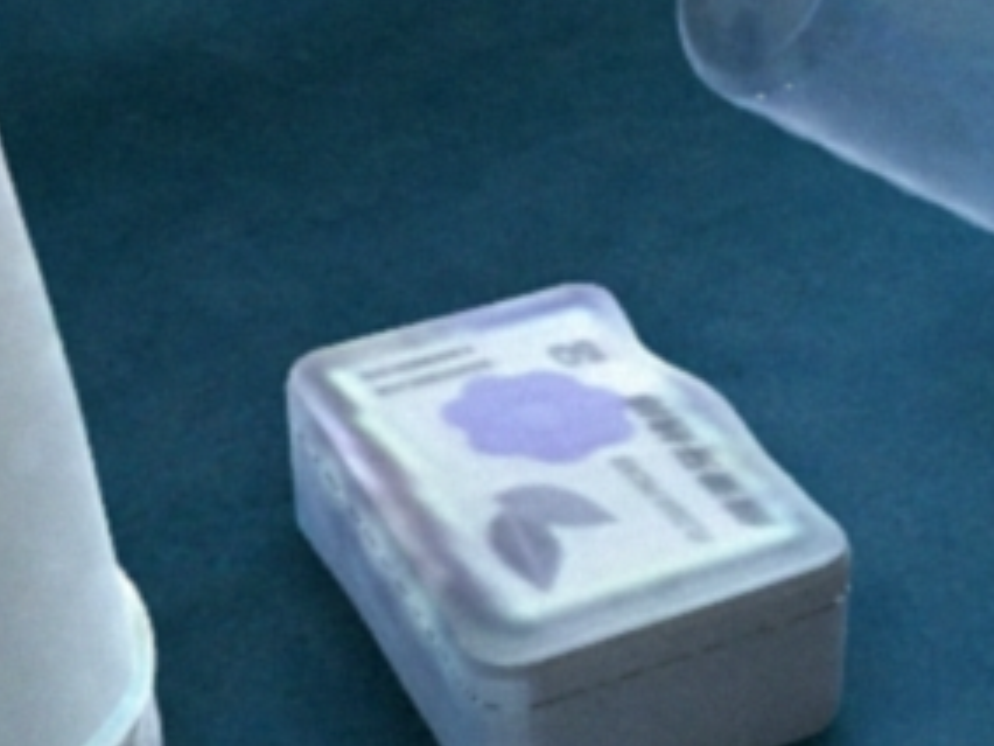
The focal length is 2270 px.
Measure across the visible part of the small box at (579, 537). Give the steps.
Actual span ~ 6.7 cm
Edge pixels: (360, 613), (780, 468)
Apparent span = sqrt((780 - 360)**2 + (613 - 468)**2) = 444 px
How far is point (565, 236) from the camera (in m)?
0.453
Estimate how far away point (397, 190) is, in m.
0.473
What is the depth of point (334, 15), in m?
0.552
